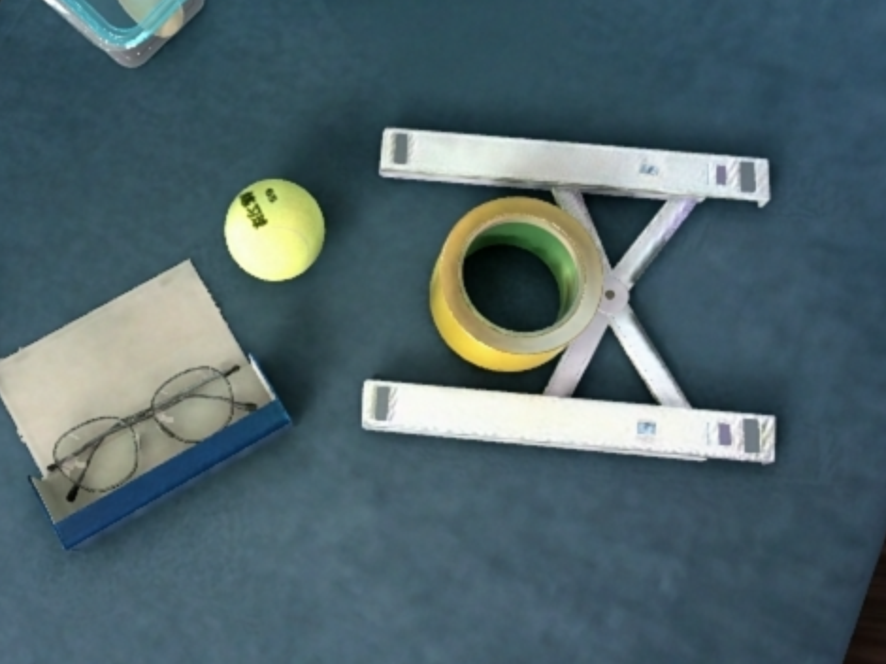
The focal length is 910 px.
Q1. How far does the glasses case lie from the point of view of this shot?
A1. around 0.623 m

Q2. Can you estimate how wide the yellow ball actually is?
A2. around 0.065 m

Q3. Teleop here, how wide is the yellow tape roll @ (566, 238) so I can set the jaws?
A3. around 0.115 m

